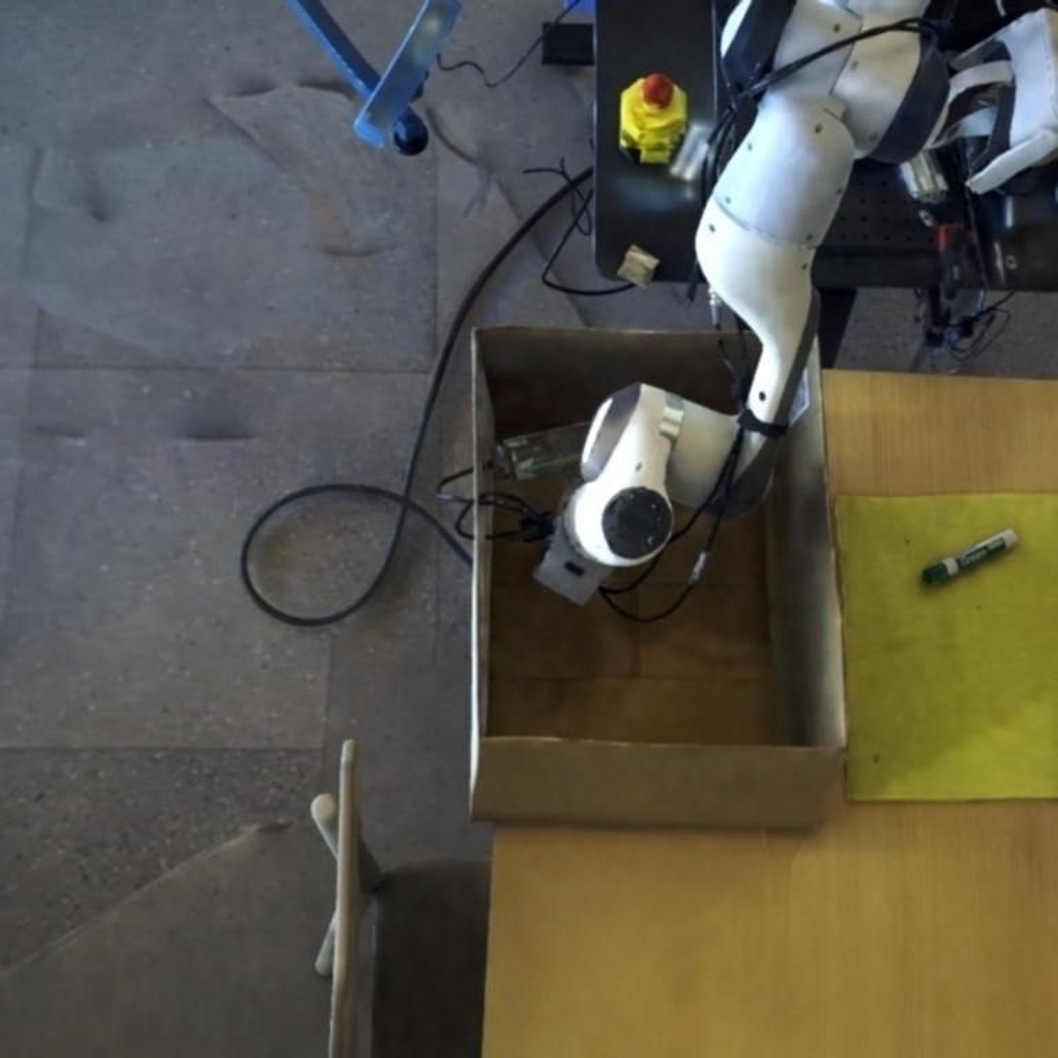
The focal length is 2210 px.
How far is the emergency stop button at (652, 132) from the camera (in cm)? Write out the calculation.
Actual span ≈ 11.0 cm
Edge pixels: (652, 165), (654, 74)
Apparent span = √((654 − 652)² + (165 − 74)²) = 91 px
Distance from the camera = focal length × actual span / apparent span = 2210 × 11.0 / 91 = 267.1 cm
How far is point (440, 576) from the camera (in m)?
3.229
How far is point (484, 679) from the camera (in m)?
2.231
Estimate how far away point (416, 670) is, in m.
3.162
